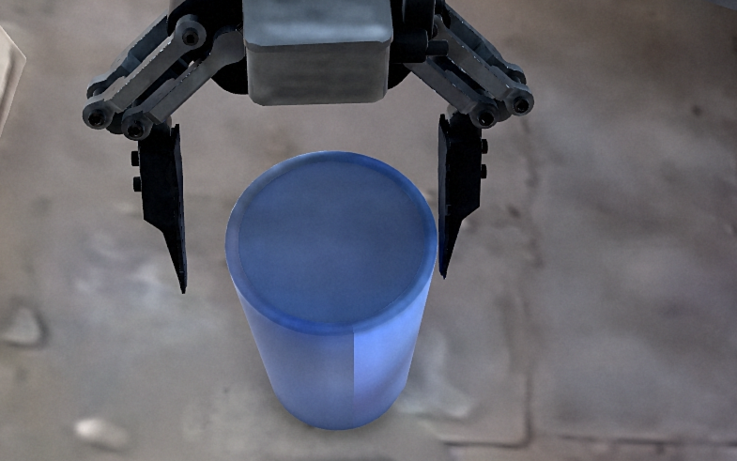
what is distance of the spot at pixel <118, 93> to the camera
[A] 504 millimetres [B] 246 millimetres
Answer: A
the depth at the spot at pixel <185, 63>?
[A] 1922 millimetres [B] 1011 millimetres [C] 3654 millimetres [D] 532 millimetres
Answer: D
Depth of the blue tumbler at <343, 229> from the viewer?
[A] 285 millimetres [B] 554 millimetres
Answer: B
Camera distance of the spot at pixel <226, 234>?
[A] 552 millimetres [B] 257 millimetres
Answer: A
